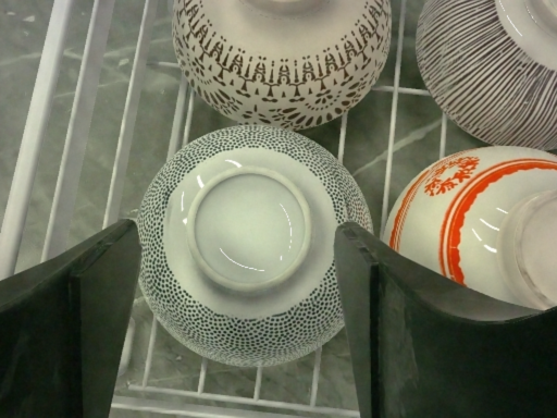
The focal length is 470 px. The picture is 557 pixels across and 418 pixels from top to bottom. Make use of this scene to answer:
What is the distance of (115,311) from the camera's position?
12.7 cm

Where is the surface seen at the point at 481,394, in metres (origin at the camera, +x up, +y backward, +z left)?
(-0.024, -0.062, -0.027)

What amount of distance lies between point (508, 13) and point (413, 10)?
11.4 centimetres

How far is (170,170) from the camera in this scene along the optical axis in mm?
202

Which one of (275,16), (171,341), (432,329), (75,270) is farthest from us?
(171,341)

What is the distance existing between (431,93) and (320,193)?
9.9 cm

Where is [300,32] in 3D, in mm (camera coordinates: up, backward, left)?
(76, -203, -10)

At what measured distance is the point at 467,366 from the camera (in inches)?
2.59

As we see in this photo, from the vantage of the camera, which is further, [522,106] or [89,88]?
[522,106]

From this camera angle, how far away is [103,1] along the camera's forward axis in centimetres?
18.8

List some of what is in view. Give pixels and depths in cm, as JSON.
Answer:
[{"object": "white wire dish rack", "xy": [44, 106], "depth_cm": 14.3}]

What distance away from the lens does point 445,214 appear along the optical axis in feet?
0.654

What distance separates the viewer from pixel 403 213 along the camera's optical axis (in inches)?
8.71

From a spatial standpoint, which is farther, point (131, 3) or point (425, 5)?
point (131, 3)

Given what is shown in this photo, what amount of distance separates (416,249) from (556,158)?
0.074m

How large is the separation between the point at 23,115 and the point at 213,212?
0.595ft

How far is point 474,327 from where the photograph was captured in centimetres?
6.3

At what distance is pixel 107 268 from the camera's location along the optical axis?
12.0 cm
